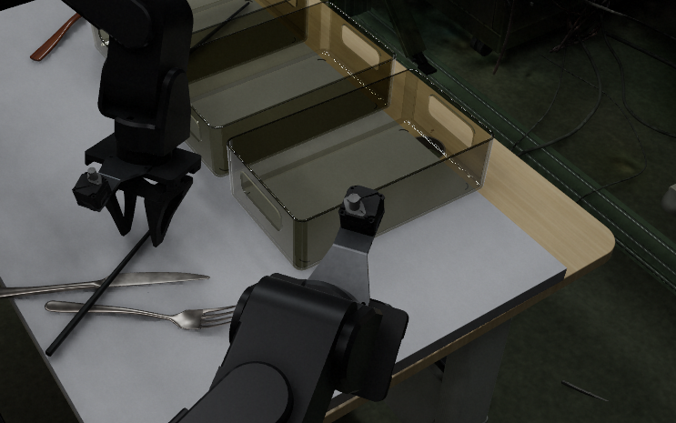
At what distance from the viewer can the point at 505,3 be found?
2157mm

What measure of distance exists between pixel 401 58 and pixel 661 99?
61.9cm

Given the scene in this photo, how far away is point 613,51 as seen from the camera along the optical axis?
2379 mm

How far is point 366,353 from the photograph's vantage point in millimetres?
603

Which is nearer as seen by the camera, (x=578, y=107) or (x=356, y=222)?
(x=356, y=222)

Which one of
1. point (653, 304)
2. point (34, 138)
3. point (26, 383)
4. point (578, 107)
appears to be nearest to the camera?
point (34, 138)

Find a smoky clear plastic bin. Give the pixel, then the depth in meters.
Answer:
(309, 163), 1.105 meters

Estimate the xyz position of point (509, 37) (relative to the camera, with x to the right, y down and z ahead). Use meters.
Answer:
(0.410, -0.415, 2.291)

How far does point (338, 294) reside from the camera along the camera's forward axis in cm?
60.4

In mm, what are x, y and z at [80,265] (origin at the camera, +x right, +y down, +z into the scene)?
(-271, 56, 982)

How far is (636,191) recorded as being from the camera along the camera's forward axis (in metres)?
2.03

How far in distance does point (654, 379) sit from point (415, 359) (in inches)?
35.37

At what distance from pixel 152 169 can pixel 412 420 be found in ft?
1.97

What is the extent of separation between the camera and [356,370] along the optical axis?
58.4 cm

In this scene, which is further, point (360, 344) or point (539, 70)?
point (539, 70)

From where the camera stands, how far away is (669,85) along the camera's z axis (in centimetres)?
230.3

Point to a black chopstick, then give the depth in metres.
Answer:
[57, 340], 0.892 metres

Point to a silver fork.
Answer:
(195, 319)

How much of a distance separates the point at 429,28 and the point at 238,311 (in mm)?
2000

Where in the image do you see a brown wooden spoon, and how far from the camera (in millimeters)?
[41,54], 1245 millimeters

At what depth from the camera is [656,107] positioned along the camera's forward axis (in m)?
2.24
